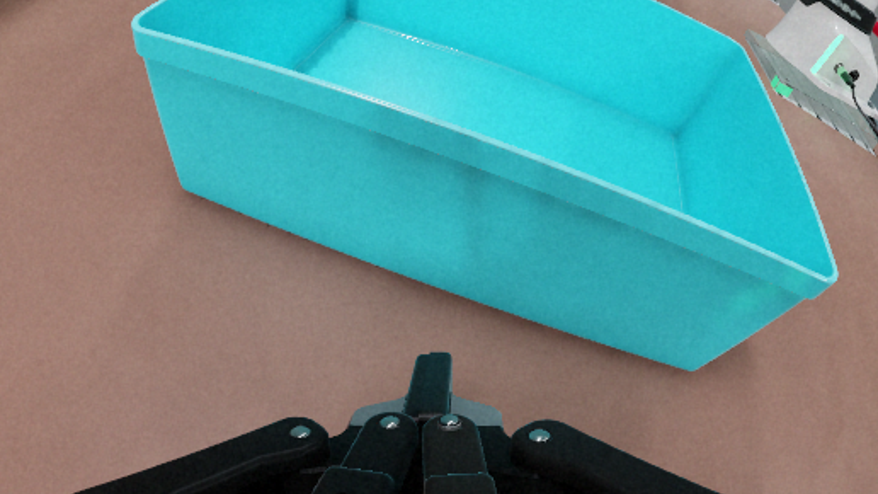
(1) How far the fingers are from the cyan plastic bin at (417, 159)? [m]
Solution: 0.081 m
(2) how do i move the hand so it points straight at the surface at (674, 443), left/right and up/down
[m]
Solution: 0.114 m to the right; 0.075 m down
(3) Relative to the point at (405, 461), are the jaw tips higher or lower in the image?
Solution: higher
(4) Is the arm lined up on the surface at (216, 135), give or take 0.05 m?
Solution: no
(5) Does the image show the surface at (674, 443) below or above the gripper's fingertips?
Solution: below
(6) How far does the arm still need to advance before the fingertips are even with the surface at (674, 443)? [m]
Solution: 0.065 m
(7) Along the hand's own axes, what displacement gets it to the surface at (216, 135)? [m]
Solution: 0.102 m to the left; 0.077 m up; 0.069 m forward
